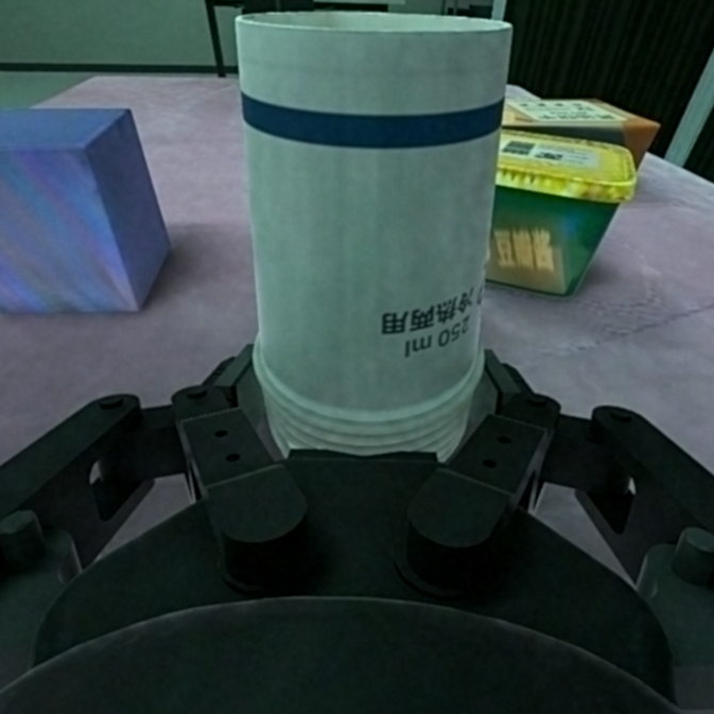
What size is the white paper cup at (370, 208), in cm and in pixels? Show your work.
True size ≈ 10.6 cm
Endpoints: (366, 434), (374, 12)
Apparent size = √((374 - 366)² + (434 - 12)²) = 422 px
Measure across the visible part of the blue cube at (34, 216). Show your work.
True size ≈ 9.7 cm
Endpoints: (33, 108), (36, 312)
Apparent size = √((36 - 33)² + (312 - 108)²) = 204 px
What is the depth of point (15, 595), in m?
0.06
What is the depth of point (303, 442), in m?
0.12
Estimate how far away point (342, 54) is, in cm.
6.6
